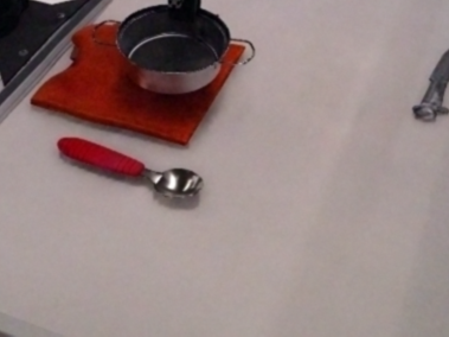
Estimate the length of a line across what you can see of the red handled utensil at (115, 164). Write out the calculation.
Real span: about 12.7 cm
Edge pixels: (58, 148), (200, 190)
Span in the image = sqrt((200 - 58)^2 + (190 - 148)^2) = 148 px
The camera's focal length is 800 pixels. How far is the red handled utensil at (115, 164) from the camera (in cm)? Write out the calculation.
Depth = focal length * real span / span in the image = 800 * 12.7 / 148 = 68.6 cm
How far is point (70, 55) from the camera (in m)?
0.790
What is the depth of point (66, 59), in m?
0.784
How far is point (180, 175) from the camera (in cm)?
64.3
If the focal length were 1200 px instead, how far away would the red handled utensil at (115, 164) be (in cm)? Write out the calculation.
Depth = focal length * real span / span in the image = 1200 * 12.7 / 148 = 103.0 cm
